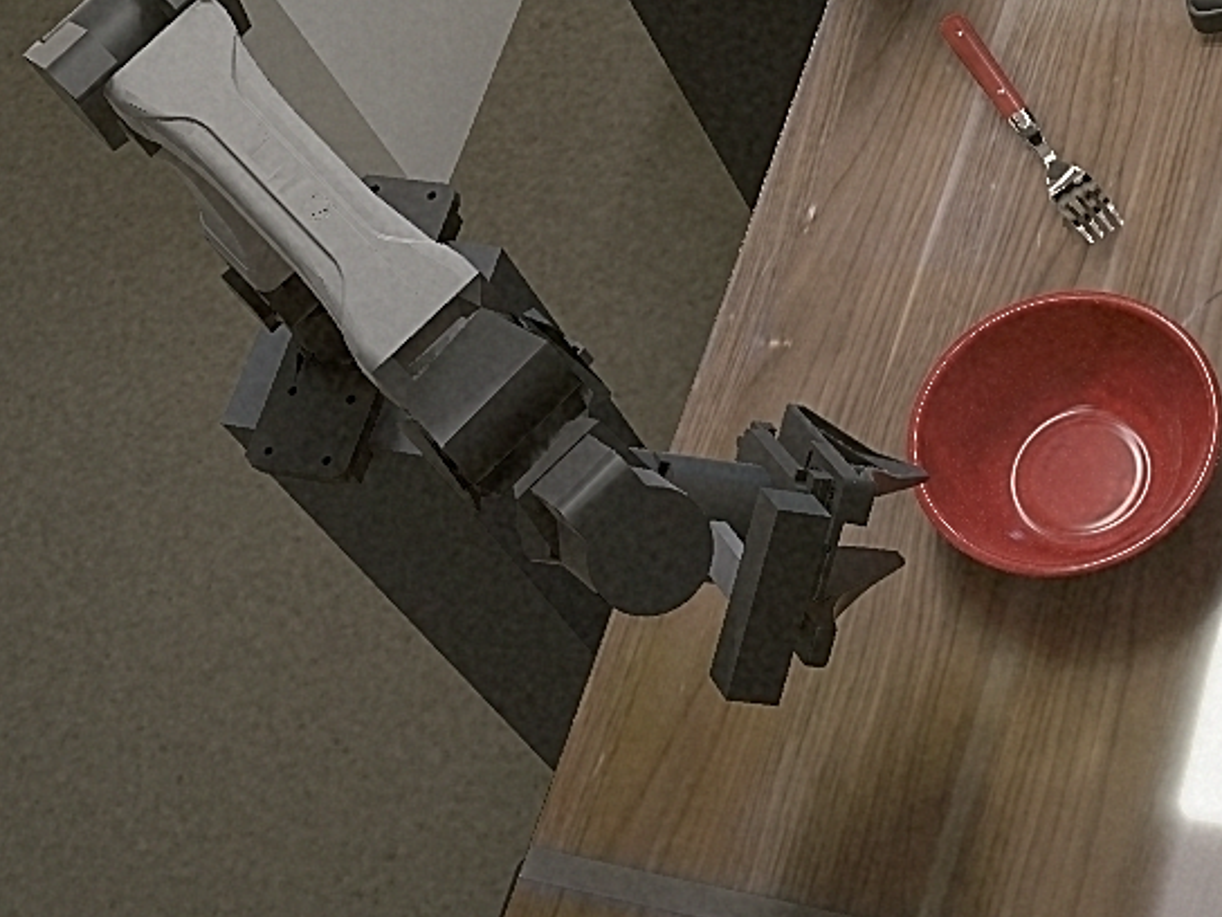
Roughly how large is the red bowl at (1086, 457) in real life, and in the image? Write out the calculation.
True span: about 16.3 cm
Edges: (952, 545), (1176, 321)
Apparent span = sqrt((1176 - 952)^2 + (545 - 321)^2) = 317 px
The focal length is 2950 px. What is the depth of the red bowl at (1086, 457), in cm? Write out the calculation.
Distance from the camera = focal length * true span / apparent span = 2950 * 16.3 / 317 = 151.7 cm
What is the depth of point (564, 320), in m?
2.801
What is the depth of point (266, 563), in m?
2.775
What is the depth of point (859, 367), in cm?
162.8
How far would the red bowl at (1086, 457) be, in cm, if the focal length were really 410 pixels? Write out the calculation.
Distance from the camera = focal length * true span / apparent span = 410 * 16.3 / 317 = 21.1 cm
